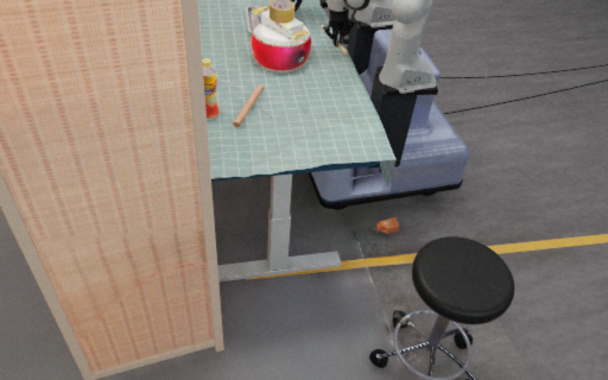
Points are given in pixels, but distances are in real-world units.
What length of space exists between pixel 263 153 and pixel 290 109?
265 millimetres

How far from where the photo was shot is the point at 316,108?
6.533 ft

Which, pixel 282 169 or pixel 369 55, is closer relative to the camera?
pixel 282 169

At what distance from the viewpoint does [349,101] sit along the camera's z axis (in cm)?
203.3

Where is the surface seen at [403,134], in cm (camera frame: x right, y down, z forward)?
(41.2, -22.9, 226.0)

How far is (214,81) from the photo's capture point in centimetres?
181.2

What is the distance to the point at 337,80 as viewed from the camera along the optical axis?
2.13 m

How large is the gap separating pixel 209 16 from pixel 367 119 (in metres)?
0.96

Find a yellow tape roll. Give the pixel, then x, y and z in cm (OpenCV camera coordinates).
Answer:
(279, 10), at (-9.1, -67.0, 202.7)

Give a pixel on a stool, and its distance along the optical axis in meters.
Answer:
[450, 284], 1.670 meters

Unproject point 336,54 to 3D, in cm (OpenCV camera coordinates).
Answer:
(13.6, -56.5, 226.0)

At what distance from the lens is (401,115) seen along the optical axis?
218.6cm

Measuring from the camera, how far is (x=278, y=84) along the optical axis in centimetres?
208.5

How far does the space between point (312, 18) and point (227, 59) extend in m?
0.51

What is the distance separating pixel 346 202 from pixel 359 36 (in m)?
0.76

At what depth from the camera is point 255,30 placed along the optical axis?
2125mm

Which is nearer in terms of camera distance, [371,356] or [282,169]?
[282,169]

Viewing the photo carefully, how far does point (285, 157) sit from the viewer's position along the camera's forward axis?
1.79 meters

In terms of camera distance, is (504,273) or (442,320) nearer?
(504,273)

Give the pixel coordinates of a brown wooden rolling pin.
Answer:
(254, 97)

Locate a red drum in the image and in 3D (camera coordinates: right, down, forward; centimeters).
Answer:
(277,50), at (-10.1, -53.0, 206.6)
